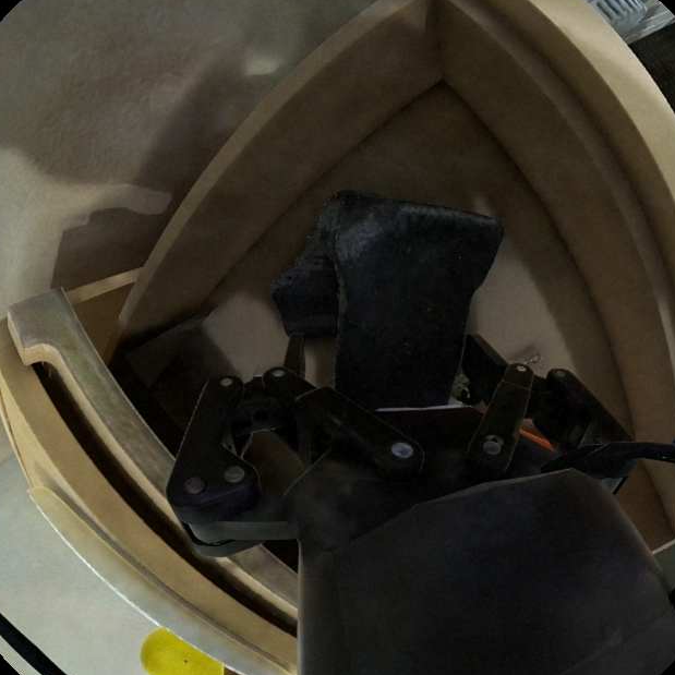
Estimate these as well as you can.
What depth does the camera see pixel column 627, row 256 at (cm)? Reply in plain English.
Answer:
Pixel column 627, row 256 appears at a camera distance of 7.8 centimeters.
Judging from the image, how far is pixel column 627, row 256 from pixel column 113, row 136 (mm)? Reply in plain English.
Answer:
A string stretched from pixel column 627, row 256 to pixel column 113, row 136 would measure 308 millimeters.
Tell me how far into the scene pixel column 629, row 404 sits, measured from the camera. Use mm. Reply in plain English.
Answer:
Along the camera's viewing axis, pixel column 629, row 404 is 160 millimeters out.
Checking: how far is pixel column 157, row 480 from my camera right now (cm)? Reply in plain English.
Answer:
Relative to the camera, pixel column 157, row 480 sits at a depth of 12.3 centimeters.
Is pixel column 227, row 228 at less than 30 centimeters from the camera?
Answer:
Yes.
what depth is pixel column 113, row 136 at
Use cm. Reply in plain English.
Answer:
Relative to the camera, pixel column 113, row 136 sits at a depth of 16.4 centimeters.
